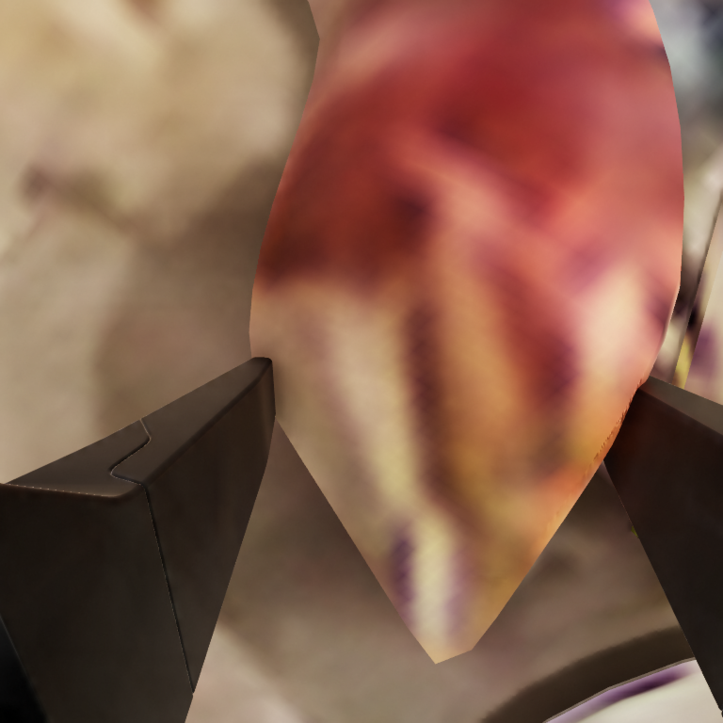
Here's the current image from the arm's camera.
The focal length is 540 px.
What is the distance between the camera and the red leaf-shaped scrap seen at column 489, row 135?
a) 0.133 metres
b) 0.055 metres
c) 0.208 metres
d) 0.085 metres
Answer: d)
How much distance separates the camera from the point at column 568, row 25?
a) 0.188 metres
b) 0.128 metres
c) 0.087 metres
Answer: c)
Looking at this photo, what's the depth of the point at column 228, row 485?
a) 0.179 metres
b) 0.082 metres
Answer: b)
